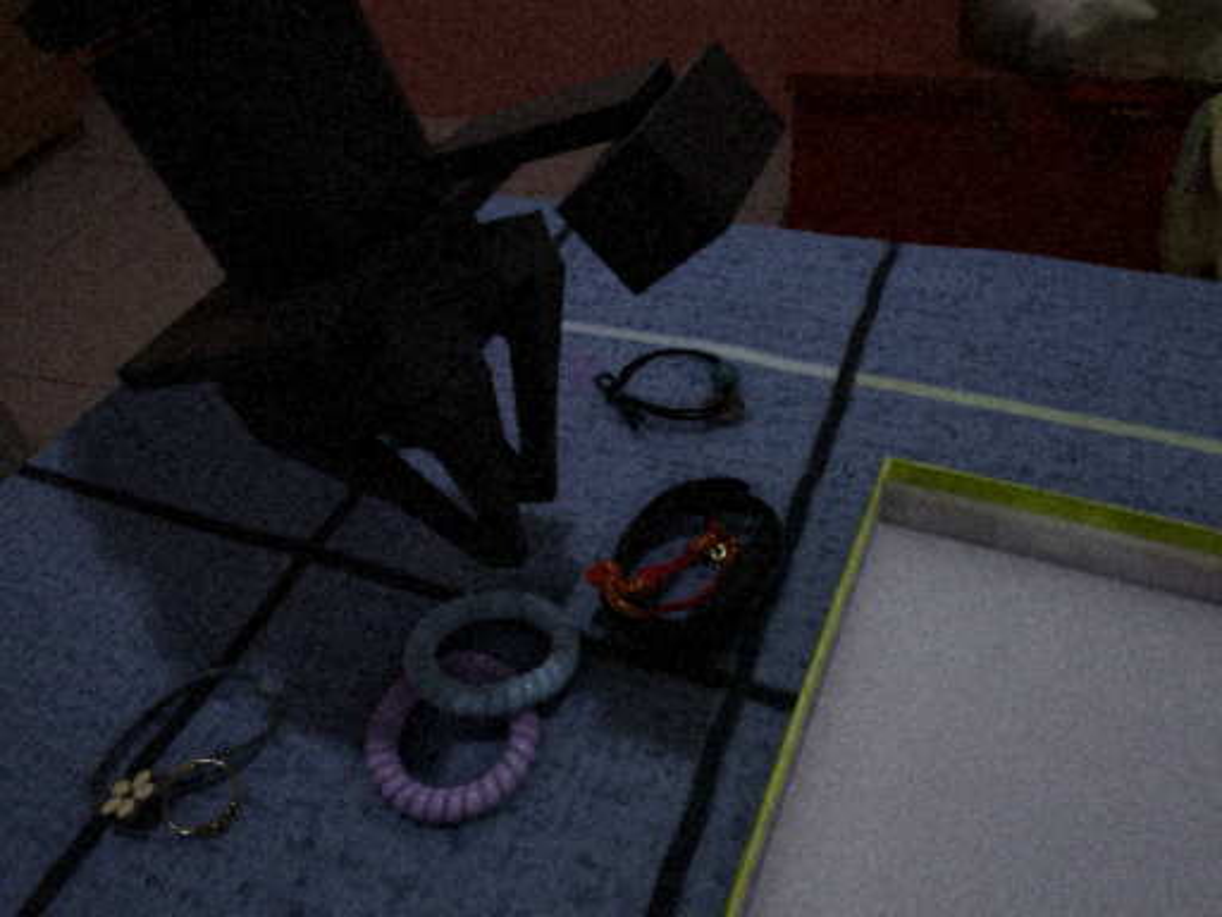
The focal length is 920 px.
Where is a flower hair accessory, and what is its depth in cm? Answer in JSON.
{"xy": [120, 805], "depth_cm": 26.4}
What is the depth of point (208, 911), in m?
0.255
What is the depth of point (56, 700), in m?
0.307
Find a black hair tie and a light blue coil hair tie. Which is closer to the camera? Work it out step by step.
Black hair tie: at (726, 383), depth ~ 38.5 cm
Light blue coil hair tie: at (562, 660), depth ~ 28.6 cm
Compare the depths: 28.6 < 38.5
Answer: light blue coil hair tie
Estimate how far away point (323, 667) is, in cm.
30.9
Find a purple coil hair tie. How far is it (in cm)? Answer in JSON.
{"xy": [437, 801], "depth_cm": 26.2}
